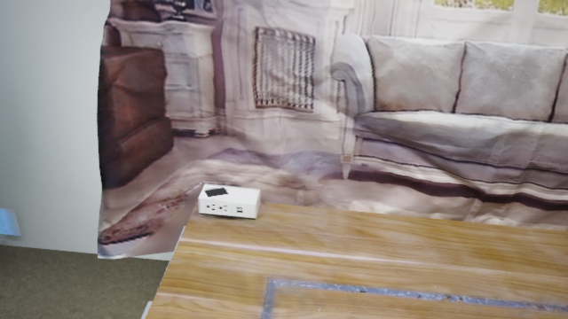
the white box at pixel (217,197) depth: 1.23 metres.
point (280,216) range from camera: 1.26 metres.
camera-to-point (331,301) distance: 1.02 metres.
